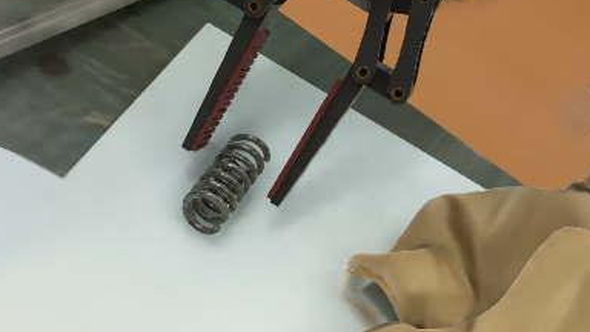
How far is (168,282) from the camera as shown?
1.743 feet

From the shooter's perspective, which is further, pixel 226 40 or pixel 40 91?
pixel 226 40

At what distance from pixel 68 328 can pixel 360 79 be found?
0.180 meters

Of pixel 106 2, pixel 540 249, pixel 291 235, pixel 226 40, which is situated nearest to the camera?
pixel 540 249

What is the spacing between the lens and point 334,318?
1.812 ft

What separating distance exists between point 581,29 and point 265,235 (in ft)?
5.591

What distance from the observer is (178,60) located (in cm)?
63.0

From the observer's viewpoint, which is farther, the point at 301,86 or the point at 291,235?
the point at 301,86

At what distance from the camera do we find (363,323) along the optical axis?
0.557 meters

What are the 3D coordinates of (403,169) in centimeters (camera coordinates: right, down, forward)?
(6.2, 0.2, 63.7)

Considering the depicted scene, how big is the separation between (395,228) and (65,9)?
215 millimetres

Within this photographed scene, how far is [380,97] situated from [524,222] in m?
0.154

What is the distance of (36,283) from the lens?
50.5 centimetres

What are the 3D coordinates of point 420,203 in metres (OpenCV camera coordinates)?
(0.070, 0.021, 0.624)

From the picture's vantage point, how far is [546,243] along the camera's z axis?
48.8 cm

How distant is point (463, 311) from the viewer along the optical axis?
54.7 centimetres

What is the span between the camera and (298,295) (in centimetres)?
55.4

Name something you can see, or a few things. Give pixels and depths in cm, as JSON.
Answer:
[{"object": "metal spring", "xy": [243, 186], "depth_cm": 56.9}]
